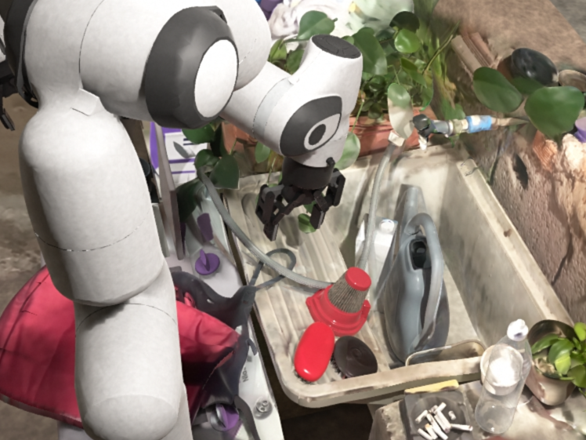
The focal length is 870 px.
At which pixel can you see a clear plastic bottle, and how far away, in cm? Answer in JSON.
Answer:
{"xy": [509, 389], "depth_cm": 123.4}

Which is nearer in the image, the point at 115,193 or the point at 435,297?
the point at 115,193

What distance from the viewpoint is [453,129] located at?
1.467 m

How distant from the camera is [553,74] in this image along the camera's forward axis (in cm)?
149.2

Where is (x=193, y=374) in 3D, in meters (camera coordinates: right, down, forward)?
(-0.157, 0.243, 1.369)

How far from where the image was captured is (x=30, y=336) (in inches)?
55.59

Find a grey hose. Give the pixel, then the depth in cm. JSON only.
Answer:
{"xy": [275, 264], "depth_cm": 150.1}

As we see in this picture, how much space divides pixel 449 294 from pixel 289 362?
1.864ft

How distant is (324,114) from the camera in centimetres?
110.7

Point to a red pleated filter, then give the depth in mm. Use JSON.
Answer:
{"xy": [325, 307], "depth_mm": 1484}

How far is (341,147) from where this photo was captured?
122.9 centimetres

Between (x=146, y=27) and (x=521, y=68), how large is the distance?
964 millimetres

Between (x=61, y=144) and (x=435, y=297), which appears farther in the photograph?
(x=435, y=297)

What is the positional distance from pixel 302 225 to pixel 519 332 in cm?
48.0

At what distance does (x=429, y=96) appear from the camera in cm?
171.8

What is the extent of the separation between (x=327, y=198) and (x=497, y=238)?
41.2cm

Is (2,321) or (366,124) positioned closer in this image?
(2,321)

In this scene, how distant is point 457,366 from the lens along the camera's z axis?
1381mm

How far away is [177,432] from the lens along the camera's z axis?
1.019m

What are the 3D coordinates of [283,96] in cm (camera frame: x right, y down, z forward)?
(-1.2, -15.6, 109.6)
